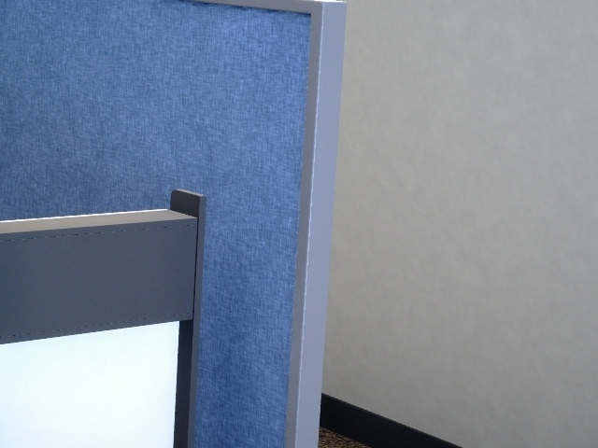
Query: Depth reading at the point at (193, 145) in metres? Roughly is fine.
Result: about 2.4 m
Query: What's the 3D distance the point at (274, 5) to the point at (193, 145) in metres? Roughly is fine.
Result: about 0.3 m
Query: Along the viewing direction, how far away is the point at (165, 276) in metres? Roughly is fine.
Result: about 2.2 m
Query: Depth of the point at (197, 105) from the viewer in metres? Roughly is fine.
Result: about 2.3 m
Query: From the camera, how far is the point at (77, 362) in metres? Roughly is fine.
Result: about 2.2 m
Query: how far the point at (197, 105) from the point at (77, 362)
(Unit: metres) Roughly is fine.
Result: about 0.4 m
